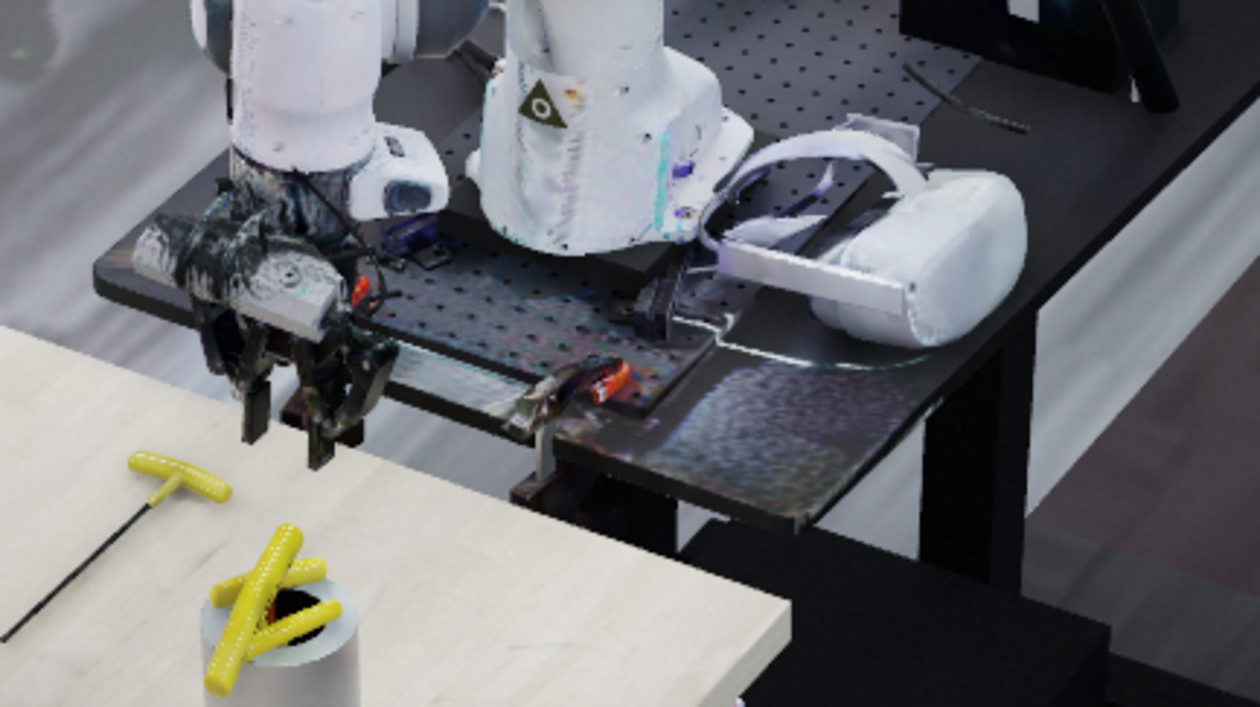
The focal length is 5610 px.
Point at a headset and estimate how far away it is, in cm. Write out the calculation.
Pixel: (865, 274)
Edge pixels: (742, 160), (1006, 296)
Size in pixels = sqrt((1006 - 742)^2 + (296 - 160)^2) = 297 px
Real size: about 21.0 cm
Depth = focal length * real size / size in pixels = 5610 * 21.0 / 297 = 396.7 cm
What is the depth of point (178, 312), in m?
4.02
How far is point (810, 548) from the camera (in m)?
4.95
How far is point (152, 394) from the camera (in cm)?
397.8
